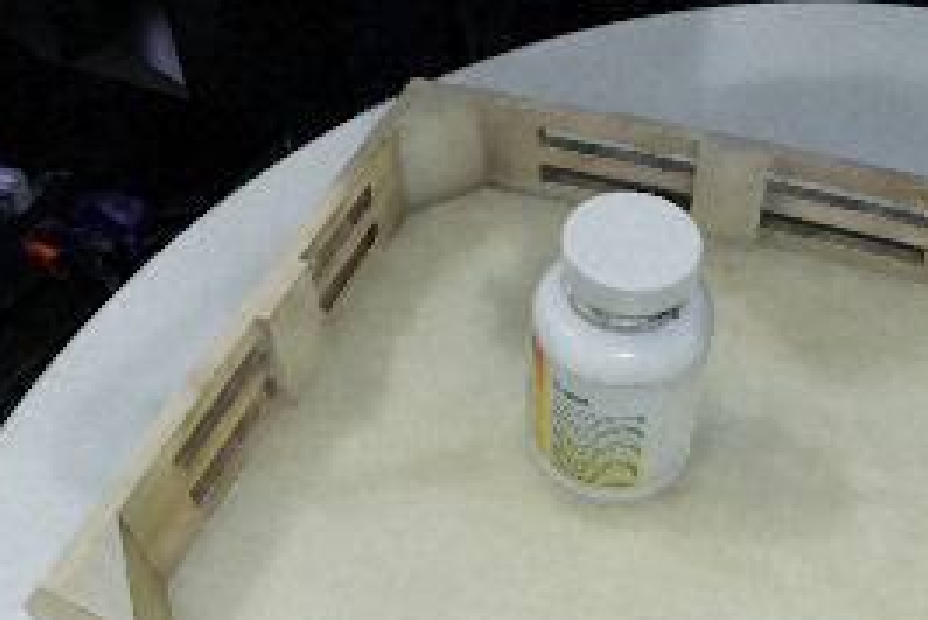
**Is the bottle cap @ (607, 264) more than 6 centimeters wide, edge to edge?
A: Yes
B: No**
B

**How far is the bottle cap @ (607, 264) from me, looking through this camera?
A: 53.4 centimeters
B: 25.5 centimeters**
B

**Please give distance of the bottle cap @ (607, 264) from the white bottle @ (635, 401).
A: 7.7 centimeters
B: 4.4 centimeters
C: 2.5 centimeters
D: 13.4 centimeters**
B

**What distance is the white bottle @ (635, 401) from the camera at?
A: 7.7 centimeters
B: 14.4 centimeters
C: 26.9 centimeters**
C

